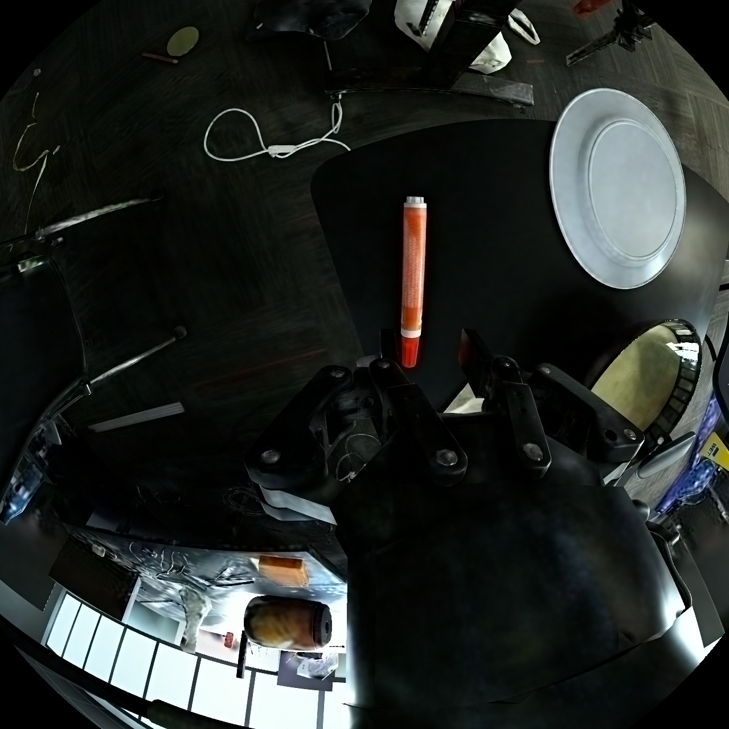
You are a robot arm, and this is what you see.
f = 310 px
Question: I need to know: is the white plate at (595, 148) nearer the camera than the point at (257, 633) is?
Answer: Yes

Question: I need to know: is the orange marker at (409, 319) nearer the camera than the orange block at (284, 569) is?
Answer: Yes

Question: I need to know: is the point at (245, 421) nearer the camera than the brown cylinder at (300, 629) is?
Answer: No

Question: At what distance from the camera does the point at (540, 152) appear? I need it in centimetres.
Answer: 17.0 centimetres

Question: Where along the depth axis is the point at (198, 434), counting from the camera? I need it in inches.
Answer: 51.1 inches

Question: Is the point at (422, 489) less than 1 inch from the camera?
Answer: No

